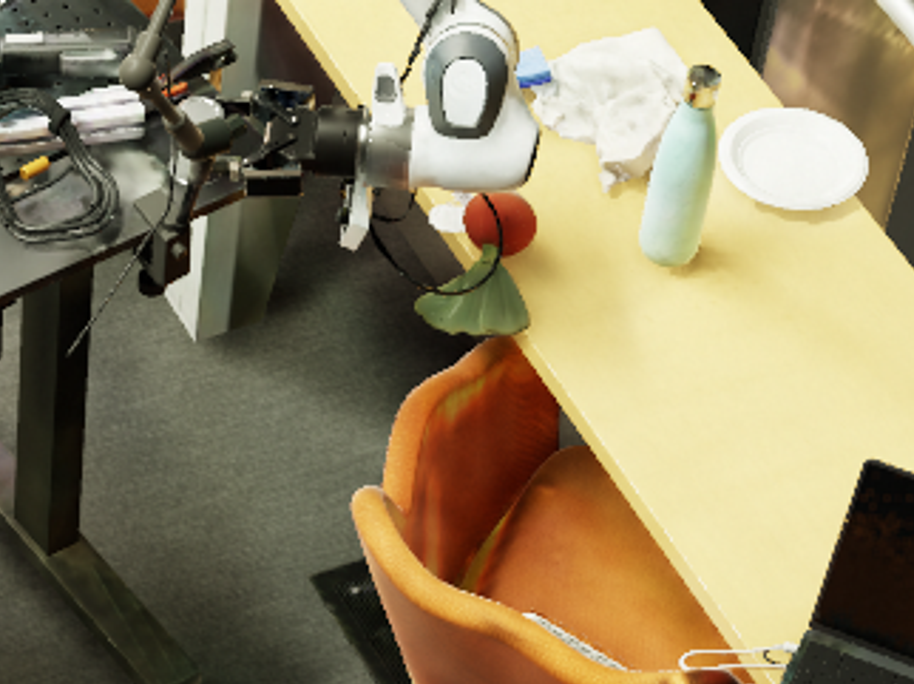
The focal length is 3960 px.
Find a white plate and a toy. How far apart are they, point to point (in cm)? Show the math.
White plate: at (830, 160), depth ≈ 457.1 cm
Toy: at (449, 316), depth ≈ 438.7 cm
Offset across the image ≈ 49.5 cm
Depth offset = 457.1 − 438.7 = 18.4 cm
Distance = √(offset across the image² + depth offset²) = √(49.5² + 18.4²) = 52.8 cm
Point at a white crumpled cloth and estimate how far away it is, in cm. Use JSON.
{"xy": [625, 123], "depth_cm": 452.2}
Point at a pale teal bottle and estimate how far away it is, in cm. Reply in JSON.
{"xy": [671, 236], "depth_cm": 440.8}
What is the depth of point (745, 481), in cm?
425.4
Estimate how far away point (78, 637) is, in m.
5.047
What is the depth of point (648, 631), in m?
4.505
